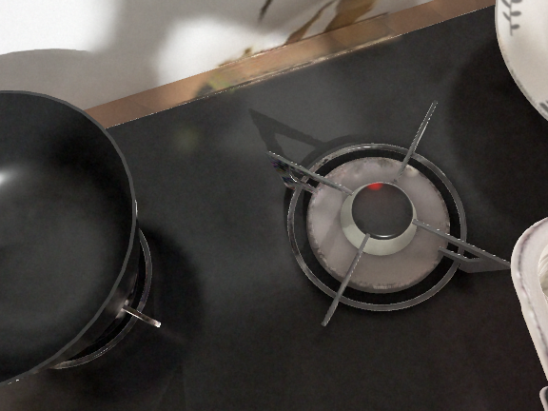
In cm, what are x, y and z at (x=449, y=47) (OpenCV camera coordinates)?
(16.6, -15.0, 52.9)

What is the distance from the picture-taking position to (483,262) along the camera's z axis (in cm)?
41.6

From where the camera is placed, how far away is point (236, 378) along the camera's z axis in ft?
1.407

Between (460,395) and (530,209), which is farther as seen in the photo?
(530,209)

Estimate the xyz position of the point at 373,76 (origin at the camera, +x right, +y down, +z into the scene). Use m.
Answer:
(0.093, -0.121, 0.521)

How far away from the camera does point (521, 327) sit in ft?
1.431

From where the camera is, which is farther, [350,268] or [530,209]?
[530,209]

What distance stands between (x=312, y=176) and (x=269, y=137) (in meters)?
0.087

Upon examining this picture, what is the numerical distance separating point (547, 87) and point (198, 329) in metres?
0.330

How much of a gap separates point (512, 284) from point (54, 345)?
35.2 cm

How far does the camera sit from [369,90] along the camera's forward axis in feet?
1.692

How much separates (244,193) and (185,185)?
2.14 inches

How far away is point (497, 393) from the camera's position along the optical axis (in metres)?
0.420

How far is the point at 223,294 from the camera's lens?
1.485ft

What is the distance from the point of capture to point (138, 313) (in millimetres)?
399

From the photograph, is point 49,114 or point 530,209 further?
point 530,209

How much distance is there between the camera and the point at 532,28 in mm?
448
